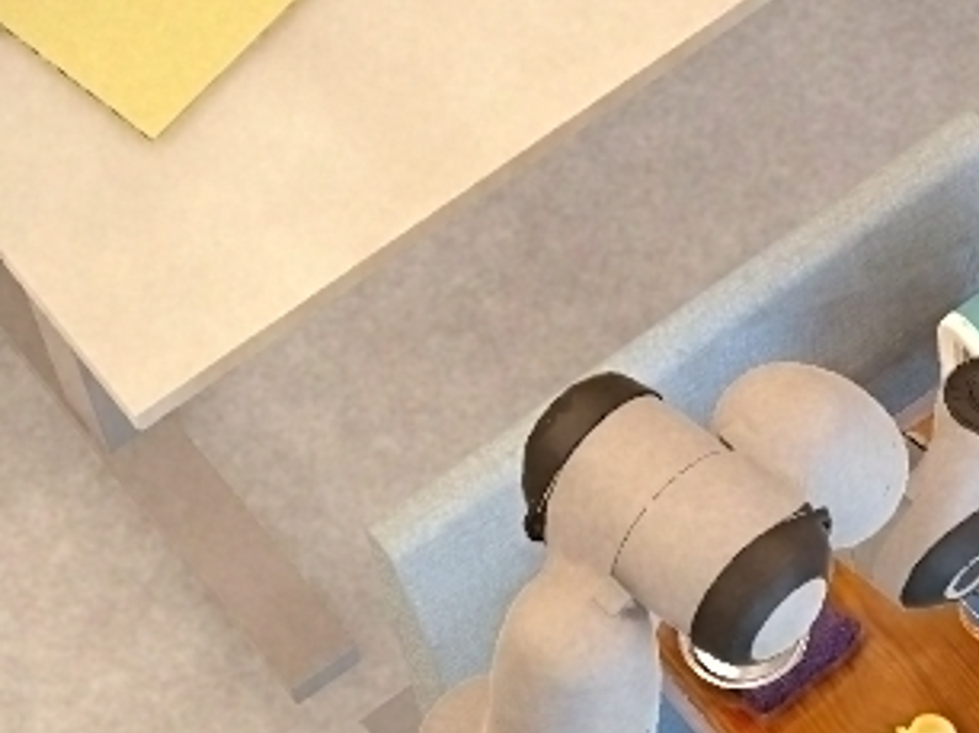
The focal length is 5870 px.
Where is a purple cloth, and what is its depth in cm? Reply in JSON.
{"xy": [817, 654], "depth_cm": 435.8}
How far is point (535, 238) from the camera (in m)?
5.33
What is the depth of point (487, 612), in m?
4.42
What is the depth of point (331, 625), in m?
5.13
